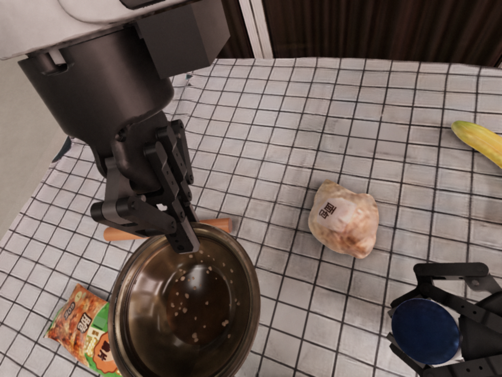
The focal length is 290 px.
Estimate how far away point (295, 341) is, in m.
0.41
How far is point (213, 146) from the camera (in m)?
0.58
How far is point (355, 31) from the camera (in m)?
0.59
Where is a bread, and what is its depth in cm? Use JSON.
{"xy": [356, 233], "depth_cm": 41.2}
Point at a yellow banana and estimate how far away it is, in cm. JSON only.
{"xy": [482, 139], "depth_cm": 43.4}
